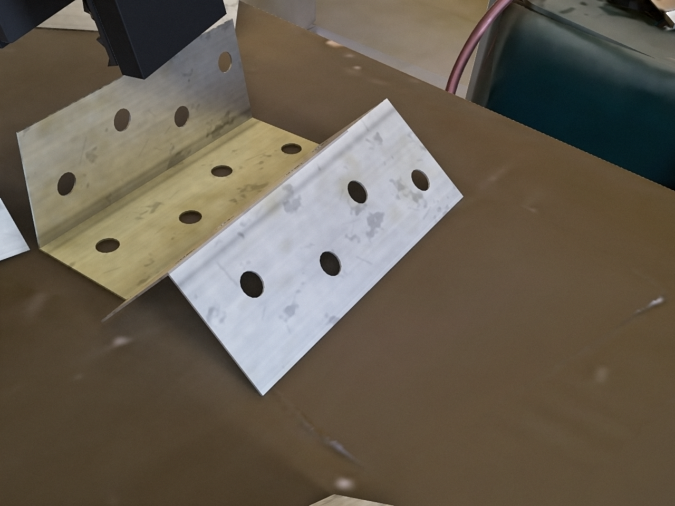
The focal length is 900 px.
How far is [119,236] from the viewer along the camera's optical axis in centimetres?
21.2

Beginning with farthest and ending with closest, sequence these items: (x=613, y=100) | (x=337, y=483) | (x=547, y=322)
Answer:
(x=613, y=100), (x=547, y=322), (x=337, y=483)

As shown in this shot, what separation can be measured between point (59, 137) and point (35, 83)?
84 millimetres

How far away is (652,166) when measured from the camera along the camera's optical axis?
3.094ft

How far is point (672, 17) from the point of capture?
3.098 feet

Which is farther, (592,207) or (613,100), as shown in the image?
(613,100)

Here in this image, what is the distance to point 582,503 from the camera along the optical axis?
0.507ft

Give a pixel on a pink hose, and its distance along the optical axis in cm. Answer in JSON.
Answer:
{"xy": [475, 39], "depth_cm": 101.1}

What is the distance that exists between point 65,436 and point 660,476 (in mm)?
108

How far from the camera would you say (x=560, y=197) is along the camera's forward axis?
0.752ft

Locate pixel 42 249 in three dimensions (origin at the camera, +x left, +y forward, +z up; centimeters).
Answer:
(6.8, 20.8, 0.1)

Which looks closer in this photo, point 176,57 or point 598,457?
point 598,457

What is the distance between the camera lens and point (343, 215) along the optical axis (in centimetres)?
20.0

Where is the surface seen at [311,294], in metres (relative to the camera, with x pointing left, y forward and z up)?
(0.005, 0.188, -0.009)

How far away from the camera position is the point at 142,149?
226mm

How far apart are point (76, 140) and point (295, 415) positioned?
8.6 centimetres

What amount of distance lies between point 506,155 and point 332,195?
0.067 meters

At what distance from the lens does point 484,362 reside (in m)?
0.182
